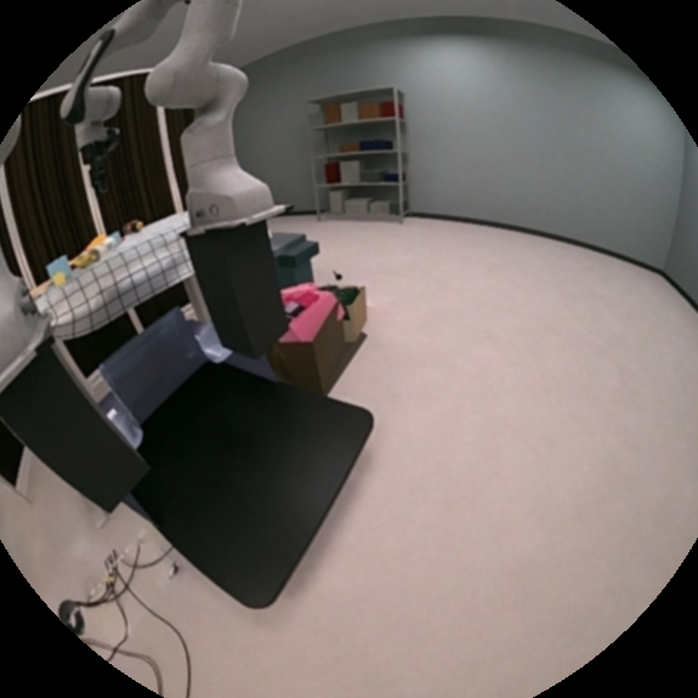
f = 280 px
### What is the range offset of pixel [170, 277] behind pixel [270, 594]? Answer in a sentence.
The range offset of pixel [170, 277] beyond pixel [270, 594] is 0.254 m.

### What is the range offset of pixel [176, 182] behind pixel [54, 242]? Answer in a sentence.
The range offset of pixel [176, 182] beyond pixel [54, 242] is 0.505 m.

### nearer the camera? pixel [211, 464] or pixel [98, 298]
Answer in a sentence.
Of pixel [211, 464] and pixel [98, 298], the one in front from the camera's view is pixel [98, 298].

